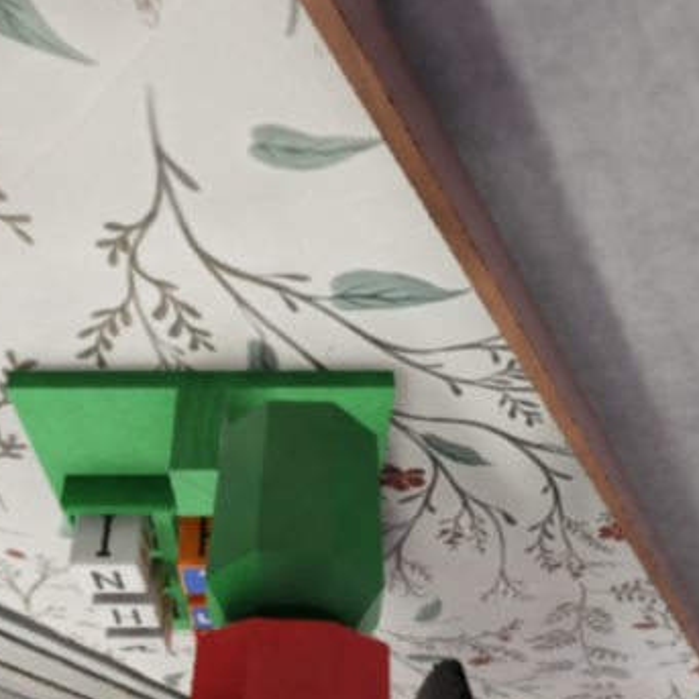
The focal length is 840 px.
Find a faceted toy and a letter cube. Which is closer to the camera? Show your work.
Faceted toy: at (298, 463), depth ≈ 10.8 cm
Letter cube: at (104, 567), depth ≈ 23.8 cm
Comparison: 10.8 < 23.8
Answer: faceted toy
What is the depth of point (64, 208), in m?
0.176
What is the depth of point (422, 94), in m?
0.143
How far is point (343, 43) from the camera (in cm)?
11.1
